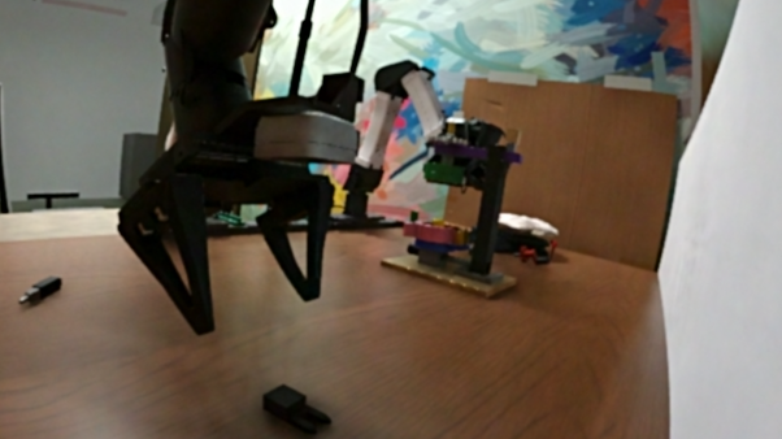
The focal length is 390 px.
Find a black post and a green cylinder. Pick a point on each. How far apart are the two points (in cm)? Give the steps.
Black post: at (491, 186), depth ≈ 59.1 cm
Green cylinder: at (451, 172), depth ≈ 61.9 cm
Offset across the image ≈ 6.4 cm
Depth offset = 61.9 − 59.1 = 2.8 cm
Distance = √(offset across the image² + depth offset²) = √(6.4² + 2.8²) = 7.0 cm
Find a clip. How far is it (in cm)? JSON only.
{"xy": [279, 404], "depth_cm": 22.3}
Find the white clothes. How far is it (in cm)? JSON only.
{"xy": [534, 226], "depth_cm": 96.9}
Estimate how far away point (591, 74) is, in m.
1.154
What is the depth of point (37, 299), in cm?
29.1
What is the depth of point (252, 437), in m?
0.203
